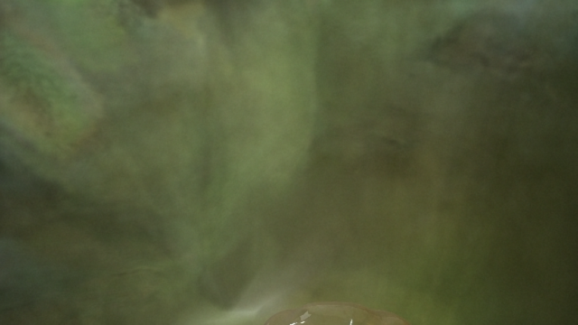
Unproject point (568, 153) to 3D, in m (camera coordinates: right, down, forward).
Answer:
(0.058, -0.002, 0.090)

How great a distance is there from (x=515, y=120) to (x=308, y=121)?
0.048m

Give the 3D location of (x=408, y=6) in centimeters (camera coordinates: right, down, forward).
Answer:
(2.6, -3.4, 9.5)

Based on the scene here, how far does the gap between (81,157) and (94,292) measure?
4.8cm

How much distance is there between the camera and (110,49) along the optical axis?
0.077m

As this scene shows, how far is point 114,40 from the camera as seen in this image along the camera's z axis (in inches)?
3.02

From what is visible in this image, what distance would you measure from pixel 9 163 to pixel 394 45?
0.082m

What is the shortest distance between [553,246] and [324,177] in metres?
0.057

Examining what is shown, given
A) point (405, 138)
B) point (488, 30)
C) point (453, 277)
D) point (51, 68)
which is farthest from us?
point (453, 277)

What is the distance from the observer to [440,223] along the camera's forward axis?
0.134m

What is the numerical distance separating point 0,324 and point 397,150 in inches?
4.03

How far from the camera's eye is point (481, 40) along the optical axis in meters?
0.096

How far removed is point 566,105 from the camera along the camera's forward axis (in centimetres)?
8.8

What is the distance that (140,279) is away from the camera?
0.111 meters

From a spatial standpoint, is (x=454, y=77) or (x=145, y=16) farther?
(x=454, y=77)

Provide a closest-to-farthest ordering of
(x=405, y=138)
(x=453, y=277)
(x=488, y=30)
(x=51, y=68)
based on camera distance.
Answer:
(x=51, y=68) → (x=488, y=30) → (x=405, y=138) → (x=453, y=277)

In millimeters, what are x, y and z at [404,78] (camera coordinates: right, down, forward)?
(28, -21, 107)

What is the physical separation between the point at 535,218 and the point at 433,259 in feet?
0.158

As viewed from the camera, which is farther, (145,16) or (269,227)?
(269,227)

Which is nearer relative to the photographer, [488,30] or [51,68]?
[51,68]

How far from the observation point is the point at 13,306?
9.5 cm

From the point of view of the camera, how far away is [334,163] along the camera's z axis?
0.393 ft

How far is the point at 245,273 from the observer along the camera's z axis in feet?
0.405
